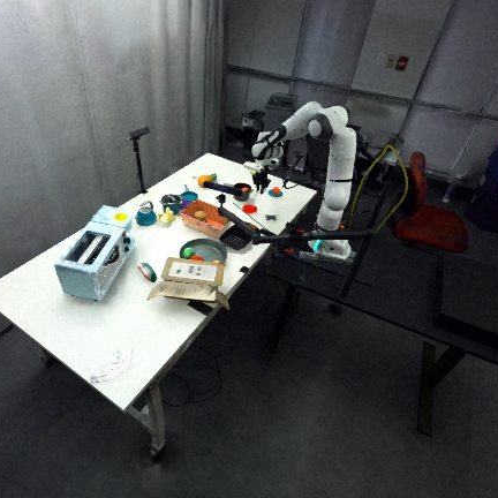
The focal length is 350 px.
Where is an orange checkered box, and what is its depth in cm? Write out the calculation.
Location: (216, 224)
Endpoints: (184, 209), (228, 227)
Span in the image = sqrt((228 - 184)^2 + (227 - 209)^2) = 48 px
Actual span: about 27.2 cm
Depth = focal length * actual span / span in the image = 350 * 27.2 / 48 = 198.3 cm
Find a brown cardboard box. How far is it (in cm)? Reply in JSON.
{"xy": [188, 279], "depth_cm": 153.2}
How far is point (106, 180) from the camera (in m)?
2.623
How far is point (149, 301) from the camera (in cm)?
158.3
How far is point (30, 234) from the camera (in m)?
2.194
